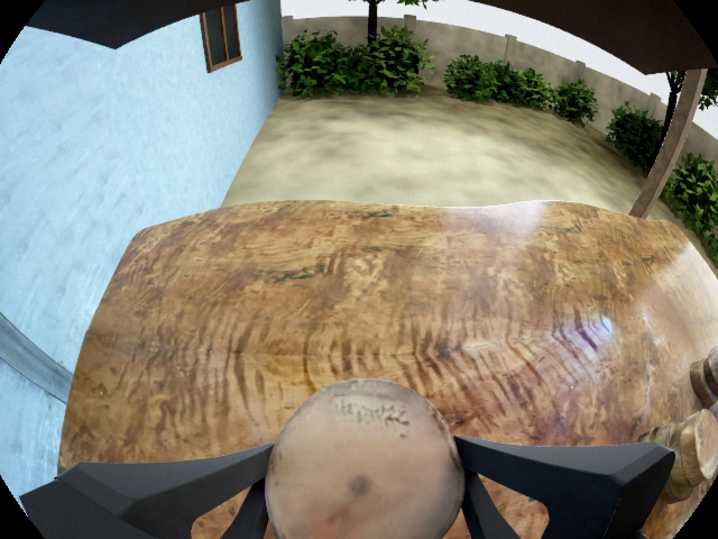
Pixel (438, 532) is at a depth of 6 centimeters.
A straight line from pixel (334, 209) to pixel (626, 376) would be 46 centimeters long.
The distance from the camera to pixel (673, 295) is 29 centimeters.
